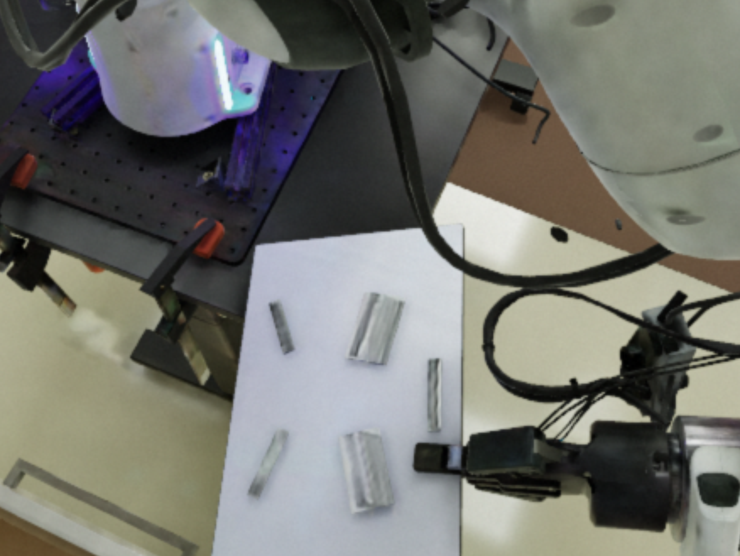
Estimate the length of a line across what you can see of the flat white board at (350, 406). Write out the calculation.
Actual size ≈ 19.6 cm
Edges: (233, 401), (462, 411)
Size in pixels = sqrt((462 - 233)^2 + (411 - 401)^2) = 229 px
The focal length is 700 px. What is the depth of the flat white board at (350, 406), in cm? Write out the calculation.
Depth = focal length * actual size / size in pixels = 700 * 19.6 / 229 = 59.9 cm
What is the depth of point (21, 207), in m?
0.719
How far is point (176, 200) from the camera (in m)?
0.710
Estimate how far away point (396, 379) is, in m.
0.561
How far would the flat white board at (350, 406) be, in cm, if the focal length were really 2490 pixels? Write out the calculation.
Depth = focal length * actual size / size in pixels = 2490 * 19.6 / 229 = 213.1 cm
